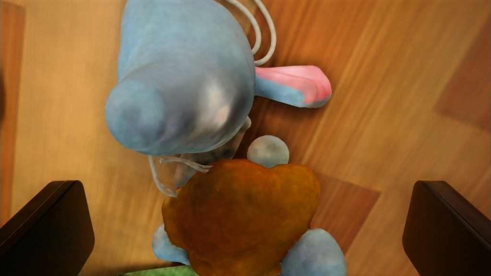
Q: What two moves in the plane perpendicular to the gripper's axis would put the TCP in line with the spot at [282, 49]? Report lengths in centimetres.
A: The alignment correction needed for the spot at [282, 49] in the gripper's frame is 1.0 centimetres right and 3.8 centimetres up.
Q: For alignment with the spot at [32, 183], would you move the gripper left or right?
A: Aligning the TCP with the spot at [32, 183] requires a shift to the left.
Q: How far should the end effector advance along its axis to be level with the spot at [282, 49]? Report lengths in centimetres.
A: Moving straight along its axis, the tool tip reaches the level of the spot at [282, 49] after 1.1 centimetres.
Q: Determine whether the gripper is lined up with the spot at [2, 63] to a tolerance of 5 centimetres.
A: no
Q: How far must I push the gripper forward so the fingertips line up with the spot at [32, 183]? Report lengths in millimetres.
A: Counting only the direction the gripper points, the spot at [32, 183] is ahead of the jaw tips by 12 millimetres.
